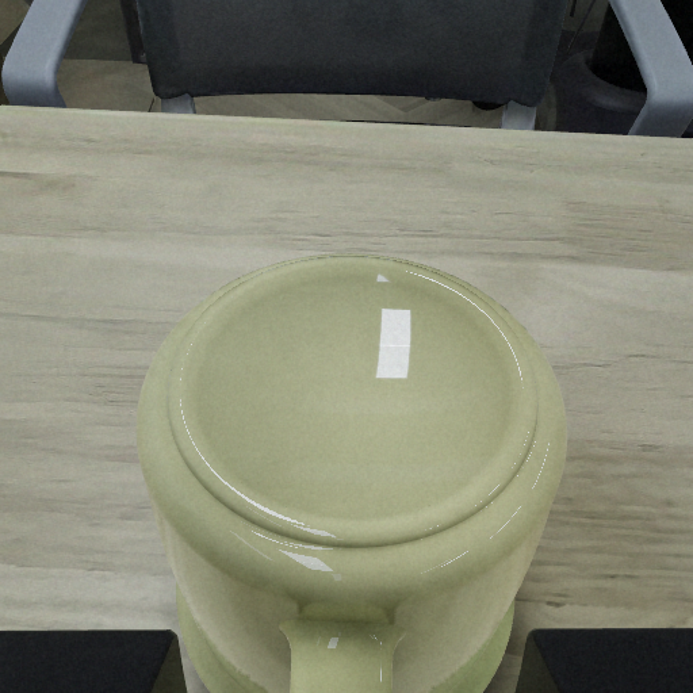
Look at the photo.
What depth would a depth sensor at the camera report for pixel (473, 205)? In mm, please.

315 mm.

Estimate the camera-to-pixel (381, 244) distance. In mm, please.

292 mm.

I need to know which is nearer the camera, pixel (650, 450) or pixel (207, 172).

Pixel (650, 450).

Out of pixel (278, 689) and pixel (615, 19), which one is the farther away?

Pixel (615, 19).

